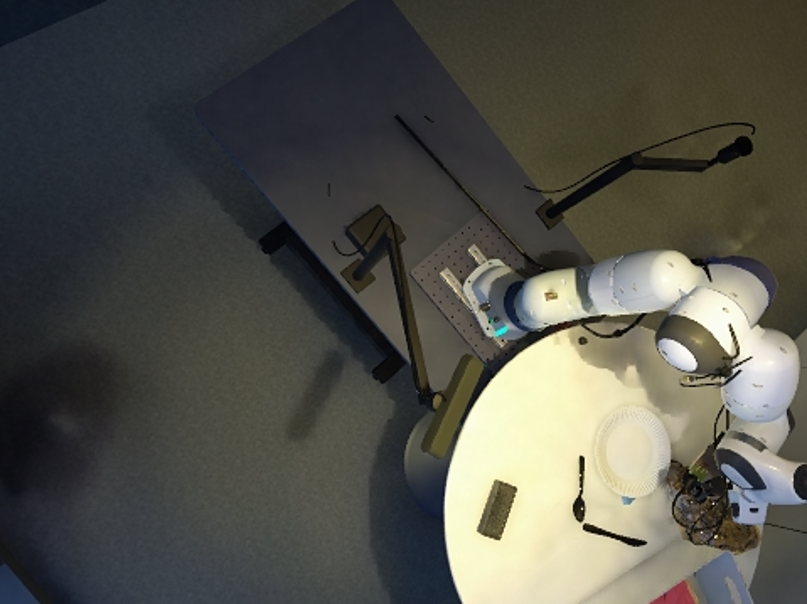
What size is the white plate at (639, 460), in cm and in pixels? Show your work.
True size: about 22.5 cm
Edge pixels: (632, 405), (632, 497)
Size in pixels = 497 - 405 = 92 px
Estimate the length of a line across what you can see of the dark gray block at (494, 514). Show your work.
True size: about 12.4 cm
Edge pixels: (488, 536), (505, 483)
Size in pixels = sqrt((505 - 488)^2 + (536 - 483)^2) = 56 px
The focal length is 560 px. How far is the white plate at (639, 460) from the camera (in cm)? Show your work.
Depth = focal length * true size / size in pixels = 560 * 22.5 / 92 = 137.0 cm
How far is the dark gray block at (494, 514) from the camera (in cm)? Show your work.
Depth = focal length * true size / size in pixels = 560 * 12.4 / 56 = 124.0 cm
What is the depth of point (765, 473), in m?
1.08
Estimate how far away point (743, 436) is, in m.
1.11
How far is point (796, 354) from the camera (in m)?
0.85
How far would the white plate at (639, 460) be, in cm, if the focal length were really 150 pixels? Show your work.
Depth = focal length * true size / size in pixels = 150 * 22.5 / 92 = 36.7 cm
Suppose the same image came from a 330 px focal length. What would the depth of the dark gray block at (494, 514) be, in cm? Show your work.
Depth = focal length * true size / size in pixels = 330 * 12.4 / 56 = 73.1 cm
